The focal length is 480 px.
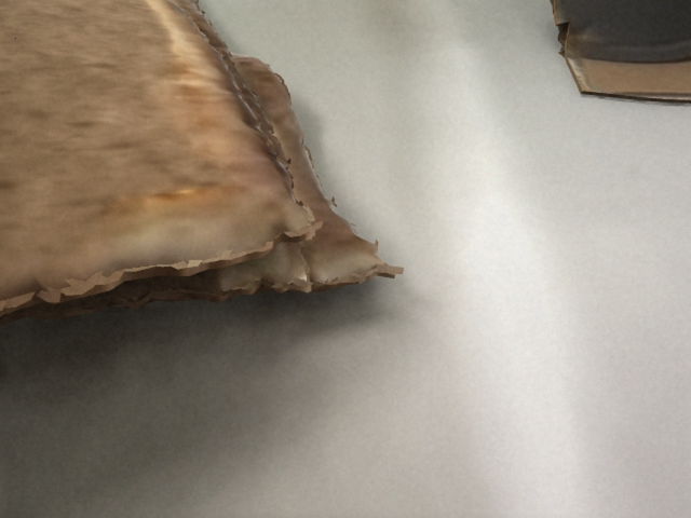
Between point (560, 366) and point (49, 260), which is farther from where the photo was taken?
point (560, 366)

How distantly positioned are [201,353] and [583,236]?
0.115 meters

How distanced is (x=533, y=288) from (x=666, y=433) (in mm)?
44

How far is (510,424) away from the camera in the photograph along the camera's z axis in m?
0.105

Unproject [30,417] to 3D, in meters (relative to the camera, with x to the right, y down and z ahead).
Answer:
(-0.065, 0.033, 0.100)

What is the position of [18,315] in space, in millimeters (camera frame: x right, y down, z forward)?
(-64, 11, 95)

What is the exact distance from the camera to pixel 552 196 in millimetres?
159

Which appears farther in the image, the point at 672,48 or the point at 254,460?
the point at 672,48

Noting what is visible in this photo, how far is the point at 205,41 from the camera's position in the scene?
150mm

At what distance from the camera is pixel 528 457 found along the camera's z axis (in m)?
0.100

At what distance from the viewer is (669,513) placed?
9.5cm

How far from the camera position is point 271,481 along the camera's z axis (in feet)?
0.309

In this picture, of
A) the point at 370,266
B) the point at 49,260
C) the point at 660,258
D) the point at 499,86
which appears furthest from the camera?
the point at 499,86

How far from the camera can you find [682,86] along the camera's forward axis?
213 mm

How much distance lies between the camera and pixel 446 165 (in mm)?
167

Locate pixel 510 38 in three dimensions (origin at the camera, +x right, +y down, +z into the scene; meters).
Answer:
(0.082, -0.110, 0.241)

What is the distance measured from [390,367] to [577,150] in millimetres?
119

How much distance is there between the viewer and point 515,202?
156 mm

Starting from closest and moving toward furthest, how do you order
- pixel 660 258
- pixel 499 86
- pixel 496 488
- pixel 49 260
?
pixel 49 260, pixel 496 488, pixel 660 258, pixel 499 86

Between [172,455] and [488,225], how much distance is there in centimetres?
10.6

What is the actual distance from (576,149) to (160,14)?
152 mm

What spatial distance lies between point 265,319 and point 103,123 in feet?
0.187

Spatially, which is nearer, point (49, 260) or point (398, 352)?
point (49, 260)
